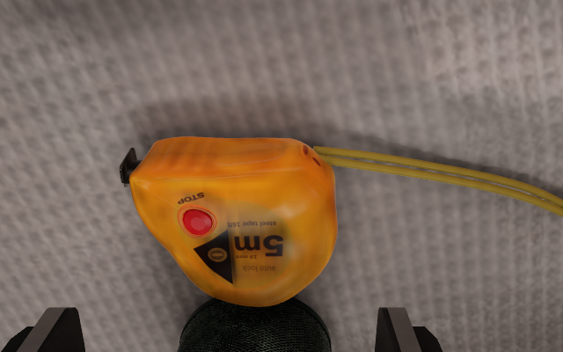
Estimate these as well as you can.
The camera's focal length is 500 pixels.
[INFO] camera depth of point <169, 141>: 19.9 cm
[INFO] viewer distance to the orange tape measure at pixel <263, 221>: 18.3 cm
[INFO] farther from lens, point <435, 173> or point <421, 328>: point <435, 173>
[INFO] more remote of point <425, 351> and point <349, 164>: point <349, 164>
[INFO] point <413, 175> distance from lens: 20.0 cm
[INFO] point <168, 178> range from camera: 17.6 cm
[INFO] spatial distance the orange tape measure at pixel <263, 221> to point <413, 175>: 6.5 cm
